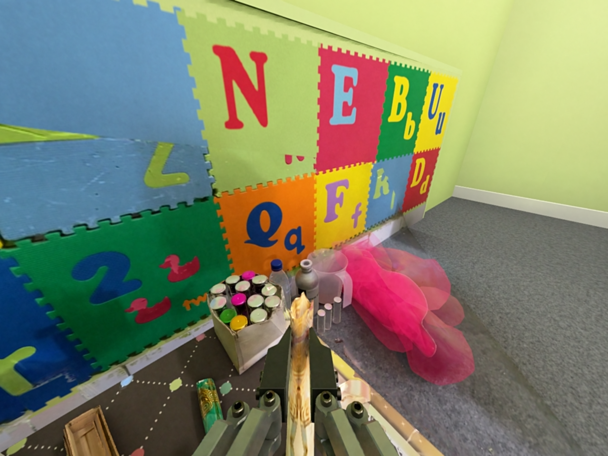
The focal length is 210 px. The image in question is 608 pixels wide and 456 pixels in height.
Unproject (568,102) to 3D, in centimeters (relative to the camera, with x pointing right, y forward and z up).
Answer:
(144.2, 114.8, 68.4)

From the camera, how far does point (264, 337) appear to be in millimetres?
292

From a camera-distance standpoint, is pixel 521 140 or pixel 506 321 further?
pixel 521 140

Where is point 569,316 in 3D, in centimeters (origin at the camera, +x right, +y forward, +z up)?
(83.4, 66.1, -27.8)

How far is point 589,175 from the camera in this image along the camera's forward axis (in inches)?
45.93

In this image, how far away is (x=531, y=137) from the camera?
4.225 ft

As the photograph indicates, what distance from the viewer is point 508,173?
141.3 centimetres

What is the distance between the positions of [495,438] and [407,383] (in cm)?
16.2

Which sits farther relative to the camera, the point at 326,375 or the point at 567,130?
the point at 567,130

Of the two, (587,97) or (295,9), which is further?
(587,97)

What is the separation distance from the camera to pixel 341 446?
0.073 meters

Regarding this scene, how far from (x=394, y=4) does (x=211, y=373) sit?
102.1 centimetres

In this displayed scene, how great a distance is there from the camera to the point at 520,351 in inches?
22.25

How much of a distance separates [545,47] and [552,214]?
94.9 cm

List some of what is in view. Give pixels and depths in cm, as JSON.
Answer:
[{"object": "green roll", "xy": [210, 394], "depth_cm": 25.2}, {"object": "empty box", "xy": [91, 446], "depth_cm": 21.0}, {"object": "pink tulle", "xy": [406, 292], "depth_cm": 58.4}]

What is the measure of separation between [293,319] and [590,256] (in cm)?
151.0

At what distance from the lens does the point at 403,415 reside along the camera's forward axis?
0.448m

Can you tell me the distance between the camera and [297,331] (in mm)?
149
